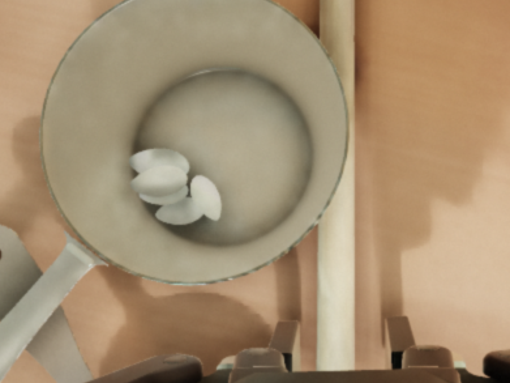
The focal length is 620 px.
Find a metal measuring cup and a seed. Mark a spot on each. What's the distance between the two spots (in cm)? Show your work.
Metal measuring cup: pixel (236, 130), depth ≈ 21.0 cm
Seed: pixel (204, 186), depth ≈ 20.3 cm
Difference in the image plane ≈ 2.1 cm
Depth difference = 21.0 - 20.3 = 0.7 cm
Total distance = √(difference in the image plane² + depth difference²) = √(2.1² + 0.7²) = 2.2 cm
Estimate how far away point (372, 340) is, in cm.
20.4
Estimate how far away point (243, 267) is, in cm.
16.9
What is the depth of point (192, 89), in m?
0.212
